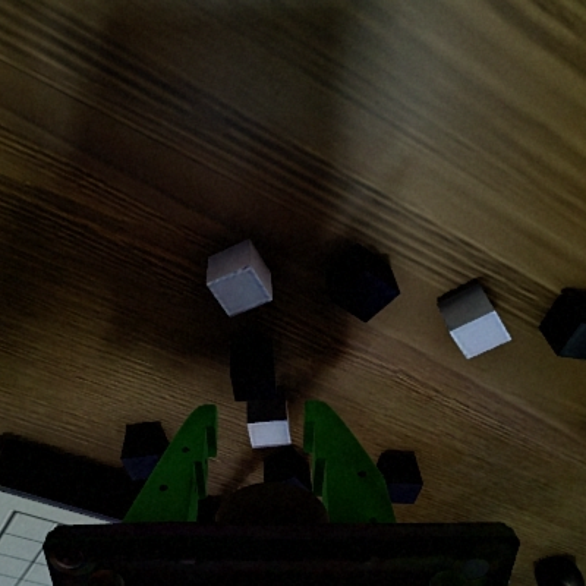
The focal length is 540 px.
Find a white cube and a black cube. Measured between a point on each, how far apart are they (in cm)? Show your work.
White cube: pixel (482, 323), depth ≈ 12.2 cm
Black cube: pixel (560, 328), depth ≈ 12.8 cm
Gap across the image ≈ 2.1 cm
Depth gap = 12.8 - 12.2 = 0.6 cm
Straight-line distance = √(gap across the image² + depth gap²) = √(2.1² + 0.6²) = 2.2 cm
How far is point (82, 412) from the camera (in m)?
0.16
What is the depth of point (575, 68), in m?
0.10
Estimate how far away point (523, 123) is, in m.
0.10
